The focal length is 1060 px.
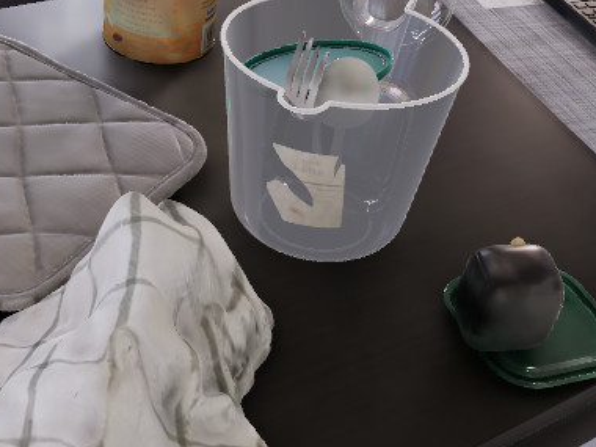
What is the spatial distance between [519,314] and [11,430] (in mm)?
264

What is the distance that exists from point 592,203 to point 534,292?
0.18 metres

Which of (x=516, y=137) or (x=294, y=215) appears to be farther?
(x=516, y=137)

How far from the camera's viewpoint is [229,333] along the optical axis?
52.1 centimetres

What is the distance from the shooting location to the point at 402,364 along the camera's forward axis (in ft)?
1.87

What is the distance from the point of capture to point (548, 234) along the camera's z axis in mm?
679

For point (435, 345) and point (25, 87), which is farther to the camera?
point (25, 87)

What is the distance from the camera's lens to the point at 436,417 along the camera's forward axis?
542mm

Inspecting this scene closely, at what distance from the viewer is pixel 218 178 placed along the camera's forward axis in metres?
0.68

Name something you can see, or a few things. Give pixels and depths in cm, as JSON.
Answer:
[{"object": "silver fork", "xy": [290, 90], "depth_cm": 53.8}, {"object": "clear jug", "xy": [342, 184], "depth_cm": 57.2}]

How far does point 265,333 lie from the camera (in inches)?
21.84

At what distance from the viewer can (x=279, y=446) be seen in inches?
20.23

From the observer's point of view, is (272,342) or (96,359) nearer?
(96,359)

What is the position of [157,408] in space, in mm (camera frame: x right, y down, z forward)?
(-61, 81, 463)

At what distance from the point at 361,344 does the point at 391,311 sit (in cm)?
3.4

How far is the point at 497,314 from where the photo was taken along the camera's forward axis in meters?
0.55

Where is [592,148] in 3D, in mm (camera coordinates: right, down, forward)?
(210, -54, 763)

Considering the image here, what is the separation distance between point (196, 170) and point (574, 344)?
24.9cm
